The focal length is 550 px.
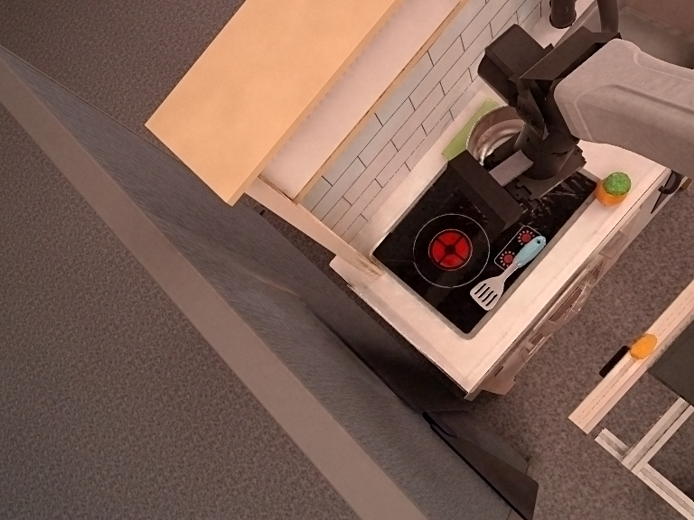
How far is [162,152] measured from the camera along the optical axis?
1240 mm

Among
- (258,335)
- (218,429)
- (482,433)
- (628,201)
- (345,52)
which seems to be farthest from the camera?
(218,429)

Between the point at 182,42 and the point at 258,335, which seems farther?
the point at 182,42

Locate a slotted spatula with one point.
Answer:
(534, 248)

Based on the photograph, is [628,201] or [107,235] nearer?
[628,201]

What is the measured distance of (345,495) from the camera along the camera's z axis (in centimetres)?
47.8

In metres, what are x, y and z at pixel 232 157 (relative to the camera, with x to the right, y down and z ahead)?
(-0.085, -0.076, 0.405)

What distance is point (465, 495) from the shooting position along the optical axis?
2.008 feet

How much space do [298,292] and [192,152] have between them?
0.55 metres

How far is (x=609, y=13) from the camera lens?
62.3cm

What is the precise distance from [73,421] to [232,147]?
1642 millimetres

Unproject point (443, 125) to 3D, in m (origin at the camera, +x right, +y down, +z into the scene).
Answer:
(0.142, -0.199, 0.807)

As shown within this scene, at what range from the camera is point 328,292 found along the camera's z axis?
1.26 meters

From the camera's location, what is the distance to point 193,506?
4.971 feet

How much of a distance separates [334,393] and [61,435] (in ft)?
4.96

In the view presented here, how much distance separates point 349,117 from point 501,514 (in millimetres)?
498

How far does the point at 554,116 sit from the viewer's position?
0.46 meters

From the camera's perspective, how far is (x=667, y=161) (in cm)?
36.8
